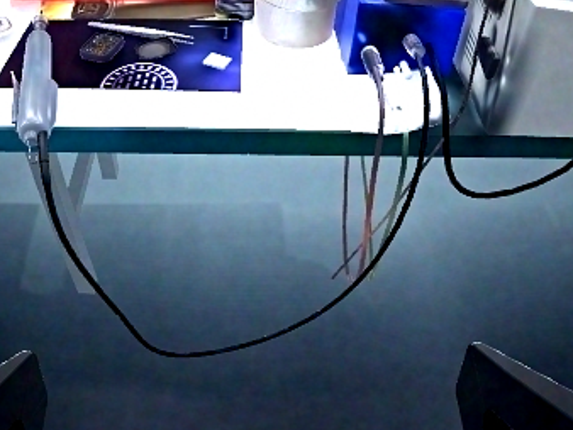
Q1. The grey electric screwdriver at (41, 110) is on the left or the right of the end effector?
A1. left

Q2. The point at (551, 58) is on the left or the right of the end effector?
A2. right

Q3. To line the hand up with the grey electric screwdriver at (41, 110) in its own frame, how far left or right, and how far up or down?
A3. left 18 cm, then down 5 cm

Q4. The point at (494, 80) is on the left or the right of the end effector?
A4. right

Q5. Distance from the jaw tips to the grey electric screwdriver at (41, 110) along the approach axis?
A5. 37 cm

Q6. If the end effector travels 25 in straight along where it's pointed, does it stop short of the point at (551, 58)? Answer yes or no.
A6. no

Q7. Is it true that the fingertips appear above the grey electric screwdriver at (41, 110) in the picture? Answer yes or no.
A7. no

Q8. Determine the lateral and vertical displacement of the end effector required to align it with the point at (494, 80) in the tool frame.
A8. right 23 cm, then down 3 cm

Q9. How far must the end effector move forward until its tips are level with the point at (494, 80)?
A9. 38 cm

